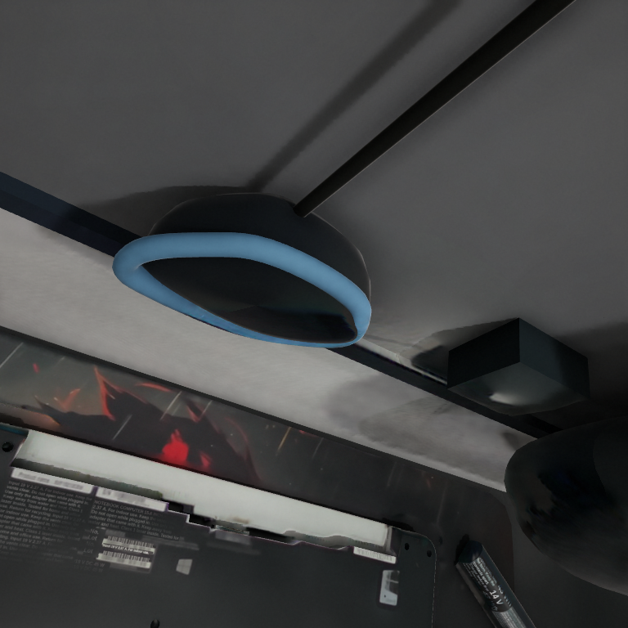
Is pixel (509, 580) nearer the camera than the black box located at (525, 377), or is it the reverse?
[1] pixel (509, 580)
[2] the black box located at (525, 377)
[2]
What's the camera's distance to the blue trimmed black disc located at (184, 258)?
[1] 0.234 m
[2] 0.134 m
[2]
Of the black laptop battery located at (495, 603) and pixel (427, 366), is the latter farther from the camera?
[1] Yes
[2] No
[2]
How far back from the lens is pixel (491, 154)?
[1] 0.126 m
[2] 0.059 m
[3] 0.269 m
[1]
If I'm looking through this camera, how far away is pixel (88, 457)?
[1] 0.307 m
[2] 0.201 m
[1]
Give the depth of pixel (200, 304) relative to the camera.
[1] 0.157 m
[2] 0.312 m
[1]
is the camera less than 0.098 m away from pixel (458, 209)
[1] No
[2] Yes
[1]
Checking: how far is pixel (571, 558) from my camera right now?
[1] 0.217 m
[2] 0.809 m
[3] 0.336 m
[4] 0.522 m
[1]
